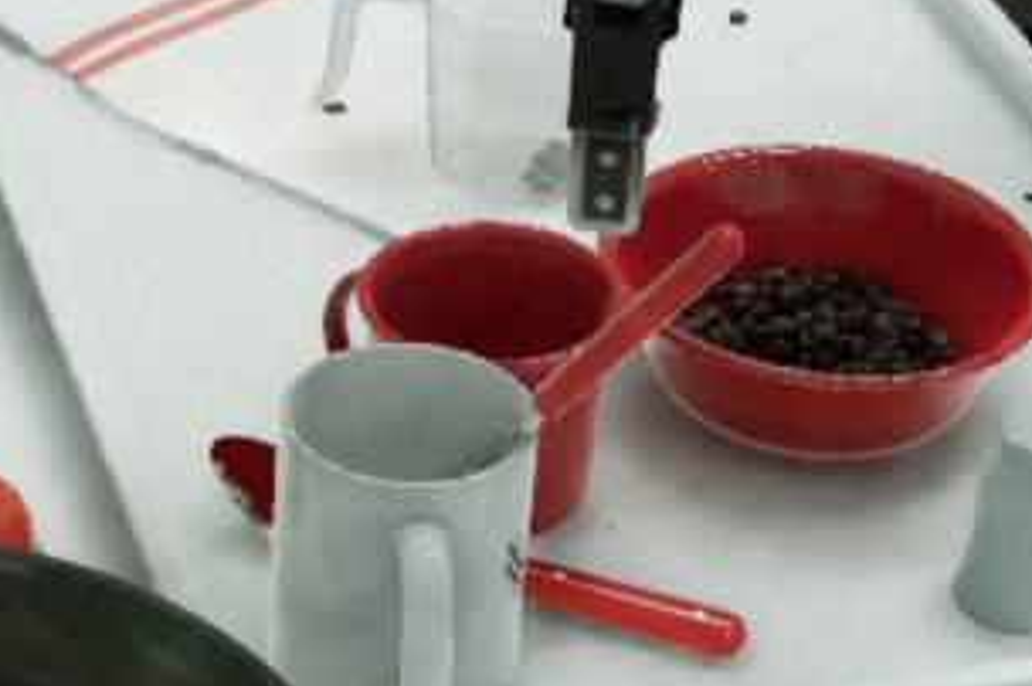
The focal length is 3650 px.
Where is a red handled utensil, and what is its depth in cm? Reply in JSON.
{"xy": [622, 337], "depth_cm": 111.1}
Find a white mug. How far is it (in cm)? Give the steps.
Position in the image: (409, 653)
Edges: (271, 536), (526, 552)
Span in the image = sqrt((526 - 271)^2 + (552 - 536)^2) = 256 px
True span ≈ 7.9 cm
Depth = focal length * true span / span in the image = 3650 * 7.9 / 256 = 112.6 cm
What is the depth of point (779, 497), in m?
1.287
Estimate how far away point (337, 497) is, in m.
1.111
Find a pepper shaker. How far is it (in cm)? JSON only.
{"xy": [999, 568], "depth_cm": 122.4}
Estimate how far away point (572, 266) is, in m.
1.267
